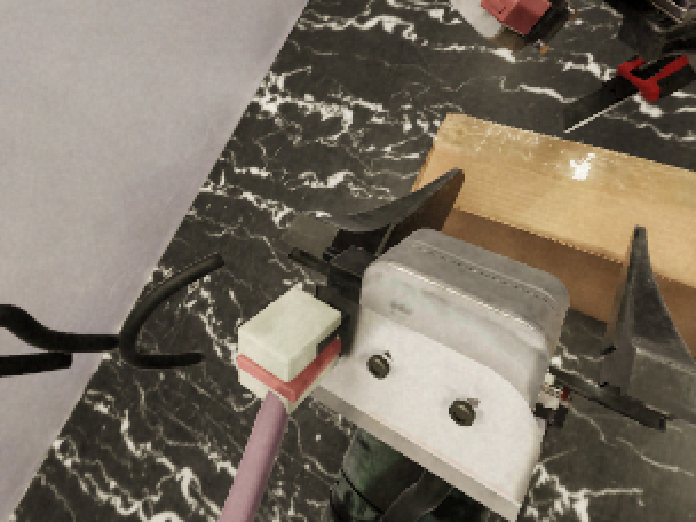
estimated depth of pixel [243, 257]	564mm
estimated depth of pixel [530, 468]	98mm
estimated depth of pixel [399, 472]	170mm
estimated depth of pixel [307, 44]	606mm
